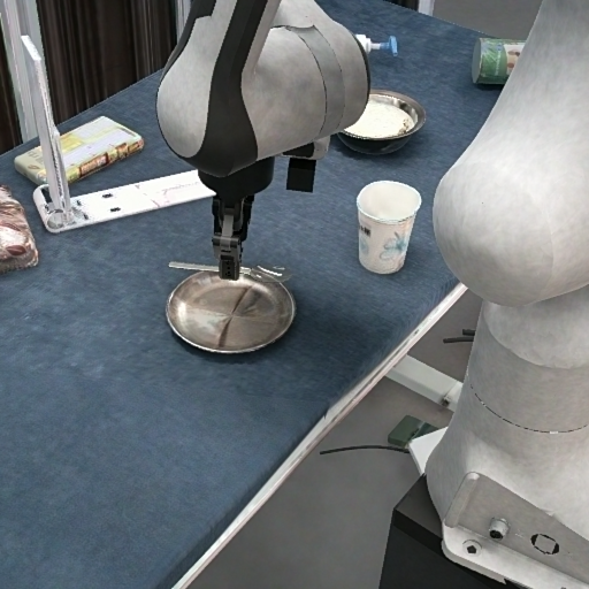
### Could you figure out which of the bowl @ (367, 147) and the spot at pixel (436, 55) is farther away?
It's the spot at pixel (436, 55).

### Could you figure out which of the yellow pack @ (86, 153) and the spot at pixel (449, 571) is farther away?
It's the yellow pack @ (86, 153).

### Could you figure out which of the spot at pixel (138, 170) and the spoon @ (260, 272) is farther away?
It's the spot at pixel (138, 170).

### Could you figure out which of the spot at pixel (227, 91) and the white cup @ (389, 206) is farther away?
It's the white cup @ (389, 206).

### Could you figure out which of the spot at pixel (374, 359) and the spot at pixel (139, 91) is farther away?
It's the spot at pixel (139, 91).

### The white folding stand @ (61, 211) is how far from the camera? Roughly is fine.
Estimated at 43 inches.

